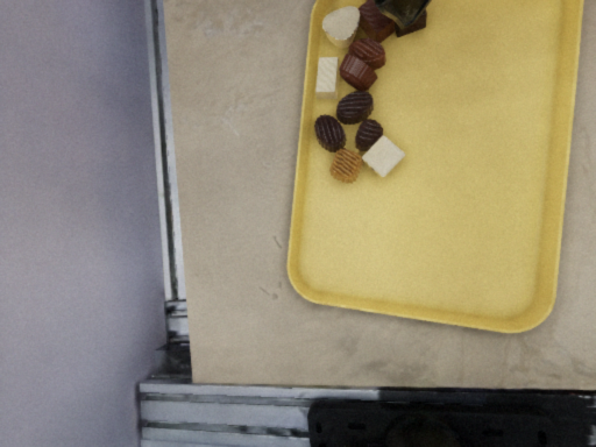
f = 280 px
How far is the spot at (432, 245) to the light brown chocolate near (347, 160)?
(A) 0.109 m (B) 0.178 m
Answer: (A)
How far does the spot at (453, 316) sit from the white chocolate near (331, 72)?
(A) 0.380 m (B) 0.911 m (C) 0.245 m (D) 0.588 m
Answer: (C)
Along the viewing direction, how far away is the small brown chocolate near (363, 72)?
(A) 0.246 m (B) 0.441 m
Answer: (A)
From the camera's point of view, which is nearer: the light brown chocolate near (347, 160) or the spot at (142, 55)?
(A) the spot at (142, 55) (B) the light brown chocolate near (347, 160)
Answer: (B)
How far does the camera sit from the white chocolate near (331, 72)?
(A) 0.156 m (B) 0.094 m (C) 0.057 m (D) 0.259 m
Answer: (D)
